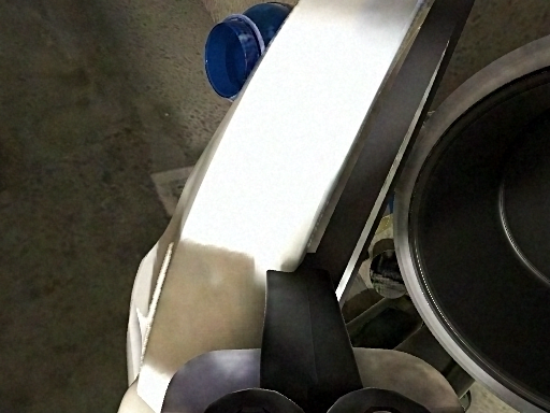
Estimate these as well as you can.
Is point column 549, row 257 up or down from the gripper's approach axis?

down

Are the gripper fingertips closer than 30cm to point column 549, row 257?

no

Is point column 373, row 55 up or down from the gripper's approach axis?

up

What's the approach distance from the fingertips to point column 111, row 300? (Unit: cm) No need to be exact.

~32cm

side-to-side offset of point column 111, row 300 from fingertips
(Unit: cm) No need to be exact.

19cm to the left

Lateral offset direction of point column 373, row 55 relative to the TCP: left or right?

right

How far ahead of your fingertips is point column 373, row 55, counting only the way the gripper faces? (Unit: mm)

~8mm

